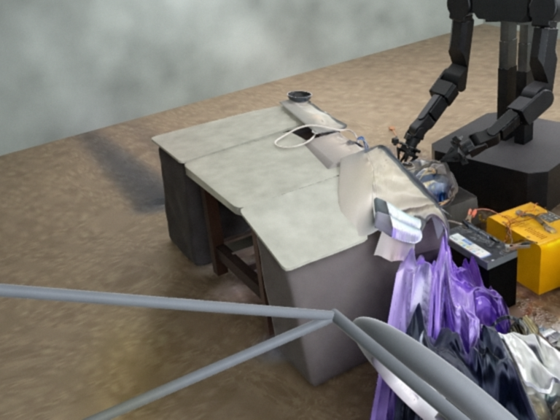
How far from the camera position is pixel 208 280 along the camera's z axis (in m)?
3.180

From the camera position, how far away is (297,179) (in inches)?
105.64

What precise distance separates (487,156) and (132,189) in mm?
1916

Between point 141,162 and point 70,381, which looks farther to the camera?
point 141,162

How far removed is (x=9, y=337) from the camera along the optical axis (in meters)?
2.961

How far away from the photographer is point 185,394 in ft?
8.311

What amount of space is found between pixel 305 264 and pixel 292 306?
0.148m

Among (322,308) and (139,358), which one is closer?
(322,308)

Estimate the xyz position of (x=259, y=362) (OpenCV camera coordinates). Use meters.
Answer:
(-0.071, 0.541, 2.647)

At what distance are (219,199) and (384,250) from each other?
0.632 metres

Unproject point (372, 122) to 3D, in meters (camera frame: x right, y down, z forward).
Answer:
(0.575, -0.543, 4.636)

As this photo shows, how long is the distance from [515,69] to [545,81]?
334 millimetres

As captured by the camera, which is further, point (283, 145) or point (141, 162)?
point (141, 162)

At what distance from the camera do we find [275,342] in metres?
1.715

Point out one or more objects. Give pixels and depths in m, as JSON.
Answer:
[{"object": "pale slab", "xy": [200, 141], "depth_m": 3.102}]

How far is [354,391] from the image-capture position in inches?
96.59

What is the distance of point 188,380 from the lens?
5.341 ft

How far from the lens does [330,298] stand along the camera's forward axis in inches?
96.78
